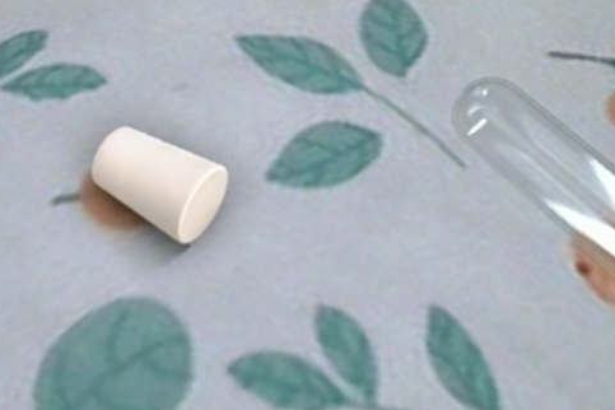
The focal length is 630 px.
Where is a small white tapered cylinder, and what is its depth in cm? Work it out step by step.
Position in the image: (152, 182)
Endpoints: (104, 139), (215, 213)
Apparent size = √((215 - 104)² + (213 - 139)²) = 133 px
True size ≈ 3.1 cm
Depth = focal length · true size / apparent size = 630 · 3.1 / 133 = 14.7 cm
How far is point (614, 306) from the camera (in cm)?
15.5
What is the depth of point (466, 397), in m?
0.141
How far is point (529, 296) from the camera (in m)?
0.155
